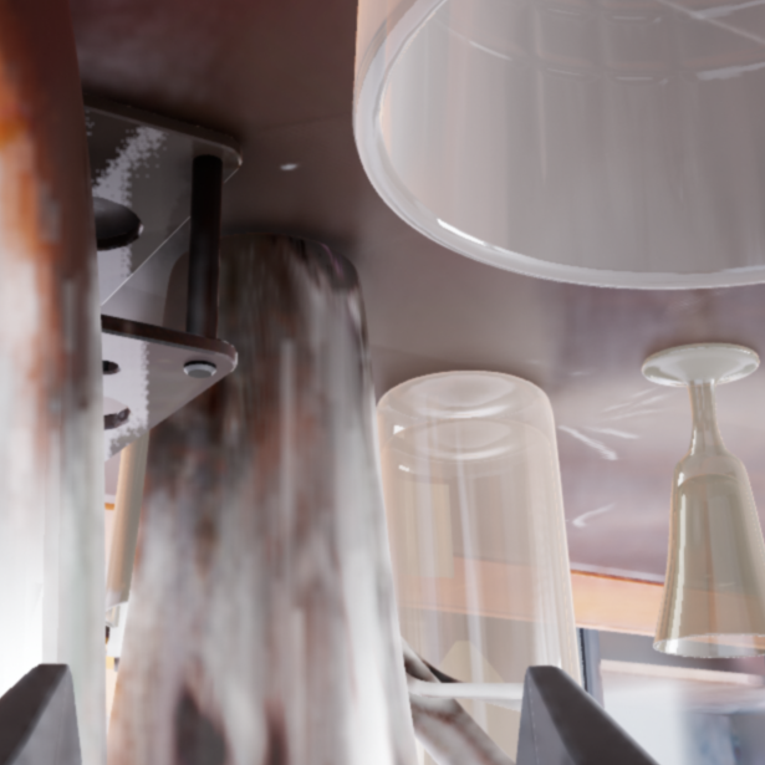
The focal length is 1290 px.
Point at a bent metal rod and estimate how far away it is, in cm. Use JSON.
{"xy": [480, 692], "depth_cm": 41.5}
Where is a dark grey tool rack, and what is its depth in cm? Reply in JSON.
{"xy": [141, 142], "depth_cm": 32.6}
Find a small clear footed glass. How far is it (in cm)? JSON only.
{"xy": [728, 571], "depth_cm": 43.2}
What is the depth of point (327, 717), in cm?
32.2
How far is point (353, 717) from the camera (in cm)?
32.6
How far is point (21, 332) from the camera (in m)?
0.197
